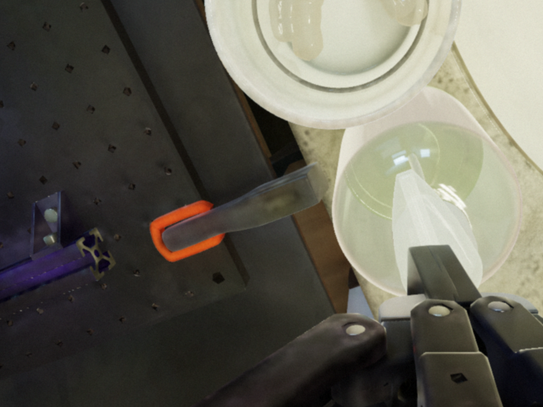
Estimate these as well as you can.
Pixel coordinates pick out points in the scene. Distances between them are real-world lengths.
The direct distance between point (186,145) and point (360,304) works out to 79.0 centimeters.
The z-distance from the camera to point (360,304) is 108.4 centimeters.
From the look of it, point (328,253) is 123.9 centimeters from the camera.
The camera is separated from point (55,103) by 35.0 centimeters.
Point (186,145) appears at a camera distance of 35.8 centimeters.
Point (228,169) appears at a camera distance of 35.8 centimeters.
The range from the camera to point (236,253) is 37.1 centimeters.
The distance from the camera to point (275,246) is 36.8 centimeters.
